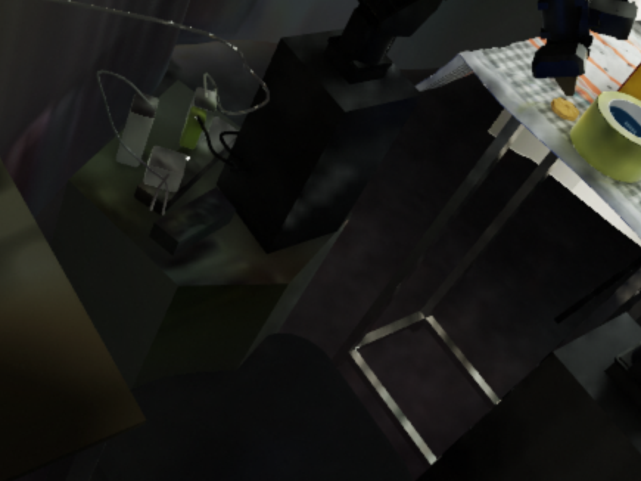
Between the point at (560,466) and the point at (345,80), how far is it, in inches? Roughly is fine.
About 20 inches
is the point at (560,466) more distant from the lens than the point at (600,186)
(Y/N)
N
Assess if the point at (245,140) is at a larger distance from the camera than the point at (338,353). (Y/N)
N
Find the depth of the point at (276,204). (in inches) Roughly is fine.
About 46 inches
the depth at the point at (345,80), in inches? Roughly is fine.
About 42 inches
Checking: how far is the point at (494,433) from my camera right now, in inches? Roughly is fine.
About 39 inches
